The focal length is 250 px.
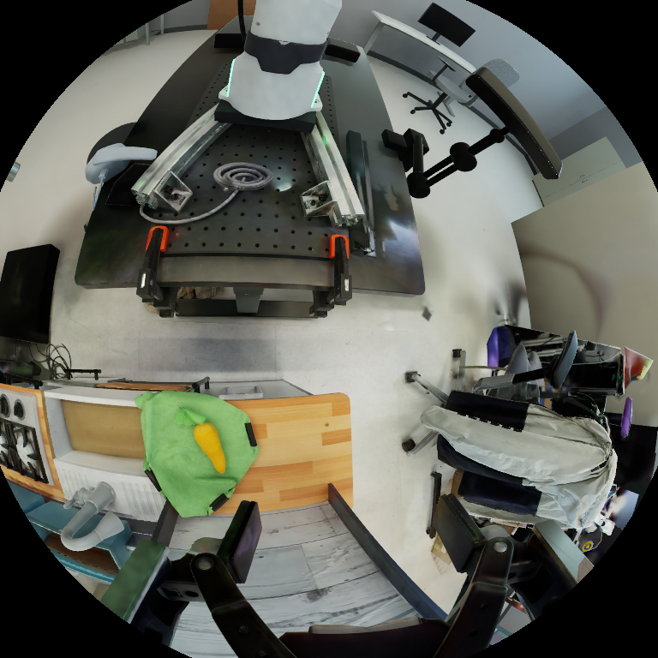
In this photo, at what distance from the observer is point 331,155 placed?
0.336 m

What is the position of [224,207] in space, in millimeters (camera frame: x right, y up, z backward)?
(-152, 177, -306)

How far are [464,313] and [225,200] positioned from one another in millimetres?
1534

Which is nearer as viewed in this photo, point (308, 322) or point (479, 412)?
point (479, 412)

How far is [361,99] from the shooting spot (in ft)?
1.507

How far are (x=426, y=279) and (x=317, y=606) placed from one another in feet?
4.795

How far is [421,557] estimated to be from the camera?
1.131 m

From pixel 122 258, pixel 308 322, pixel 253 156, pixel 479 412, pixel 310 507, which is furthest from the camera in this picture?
pixel 308 322

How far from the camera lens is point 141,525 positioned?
0.284 metres

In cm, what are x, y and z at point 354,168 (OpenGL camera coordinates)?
(4.6, 29.5, -38.4)

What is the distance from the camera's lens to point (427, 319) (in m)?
1.307

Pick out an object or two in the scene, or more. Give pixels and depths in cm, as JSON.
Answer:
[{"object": "green towel", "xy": [210, 488], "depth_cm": 36.7}, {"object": "jacket", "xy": [535, 438], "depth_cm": 43.4}, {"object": "carrot plush toy", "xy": [208, 435], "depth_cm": 35.7}]

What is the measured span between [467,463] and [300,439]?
62.9 centimetres

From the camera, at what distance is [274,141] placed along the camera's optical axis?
1.131 feet

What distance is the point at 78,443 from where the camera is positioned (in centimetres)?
33.6

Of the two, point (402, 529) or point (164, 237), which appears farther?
point (402, 529)

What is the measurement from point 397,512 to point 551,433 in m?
1.065

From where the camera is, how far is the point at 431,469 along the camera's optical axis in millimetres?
1215
